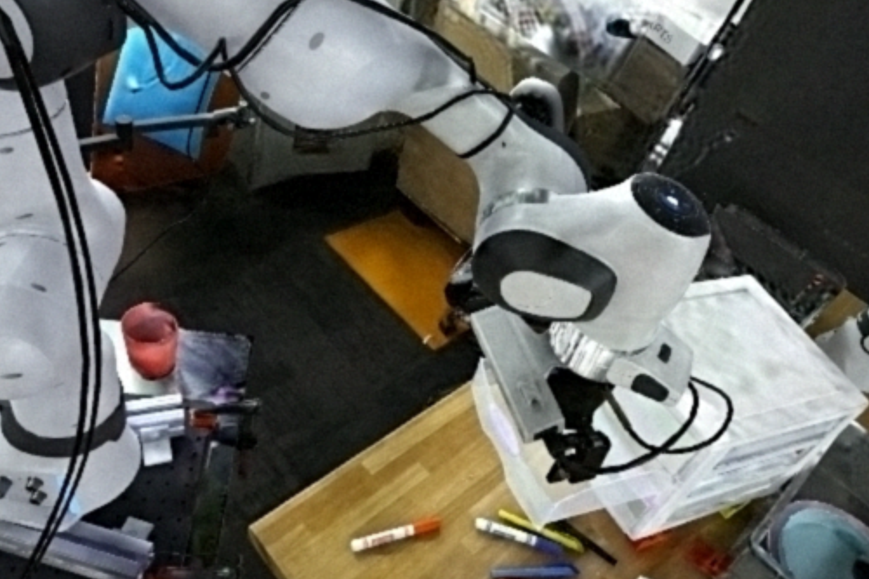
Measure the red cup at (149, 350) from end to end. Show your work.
Actual size ≈ 12.0 cm
Endpoints: (149, 302), (149, 380)
Size in the image = 380 - 302 = 78 px
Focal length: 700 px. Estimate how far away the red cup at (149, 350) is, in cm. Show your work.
Distance from the camera = focal length × actual size / size in the image = 700 × 12.0 / 78 = 107.7 cm
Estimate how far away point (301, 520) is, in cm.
100.4
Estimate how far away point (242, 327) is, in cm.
220.6
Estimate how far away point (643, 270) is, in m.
0.53
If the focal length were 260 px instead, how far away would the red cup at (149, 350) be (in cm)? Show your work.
Distance from the camera = focal length × actual size / size in the image = 260 × 12.0 / 78 = 40.0 cm
